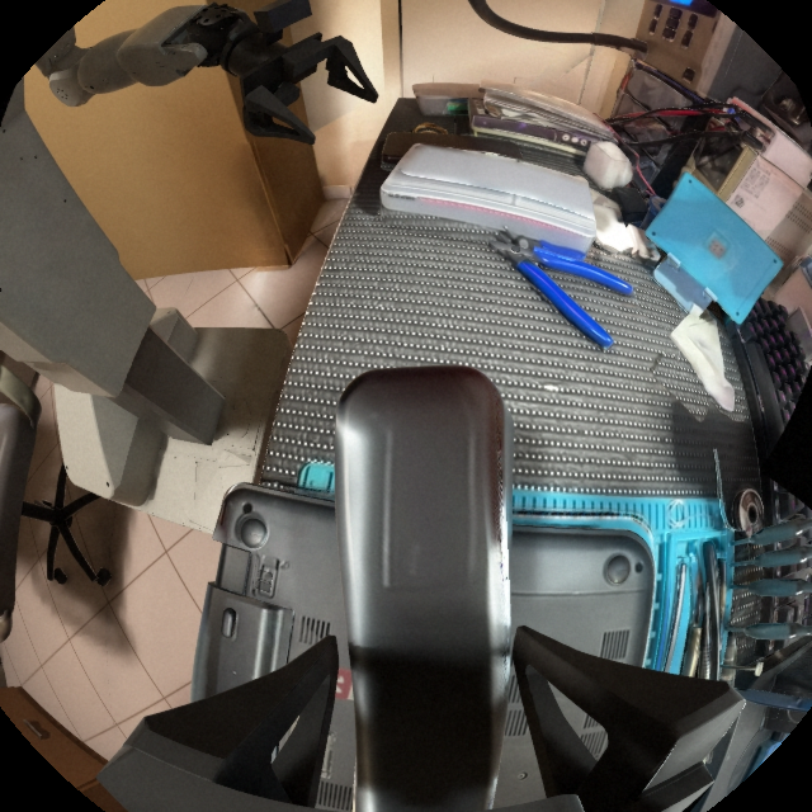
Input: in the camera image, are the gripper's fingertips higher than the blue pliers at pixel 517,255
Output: No
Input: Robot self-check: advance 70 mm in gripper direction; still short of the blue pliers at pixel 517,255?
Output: Yes
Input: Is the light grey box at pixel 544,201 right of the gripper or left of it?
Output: right
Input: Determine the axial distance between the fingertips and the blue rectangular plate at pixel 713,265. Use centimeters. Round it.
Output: 11
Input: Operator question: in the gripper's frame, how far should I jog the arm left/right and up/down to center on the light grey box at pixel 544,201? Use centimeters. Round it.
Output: 11 to the right, then 25 up
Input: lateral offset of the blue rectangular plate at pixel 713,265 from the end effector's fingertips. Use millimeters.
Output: 257 to the right
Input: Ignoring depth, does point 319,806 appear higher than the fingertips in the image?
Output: No
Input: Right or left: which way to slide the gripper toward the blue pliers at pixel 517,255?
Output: right
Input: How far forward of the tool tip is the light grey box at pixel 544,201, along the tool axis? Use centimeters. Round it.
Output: 15
